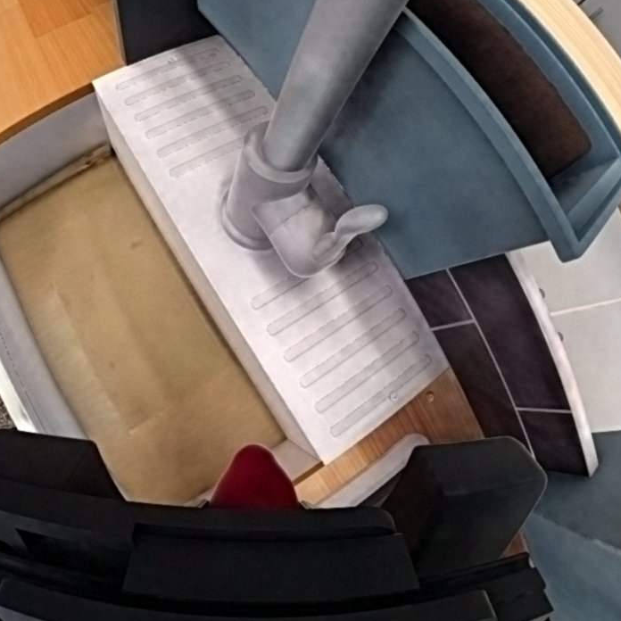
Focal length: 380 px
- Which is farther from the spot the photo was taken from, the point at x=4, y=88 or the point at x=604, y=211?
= point at x=4, y=88
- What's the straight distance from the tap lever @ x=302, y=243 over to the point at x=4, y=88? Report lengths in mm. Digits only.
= 279
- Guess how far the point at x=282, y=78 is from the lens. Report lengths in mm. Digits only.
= 178
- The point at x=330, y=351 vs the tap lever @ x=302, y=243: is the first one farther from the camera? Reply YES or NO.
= YES.
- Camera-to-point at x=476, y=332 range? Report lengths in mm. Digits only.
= 217
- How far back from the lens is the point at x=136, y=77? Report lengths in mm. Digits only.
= 227
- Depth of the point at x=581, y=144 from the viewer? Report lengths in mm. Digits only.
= 119
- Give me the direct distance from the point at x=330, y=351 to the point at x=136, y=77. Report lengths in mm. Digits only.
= 247
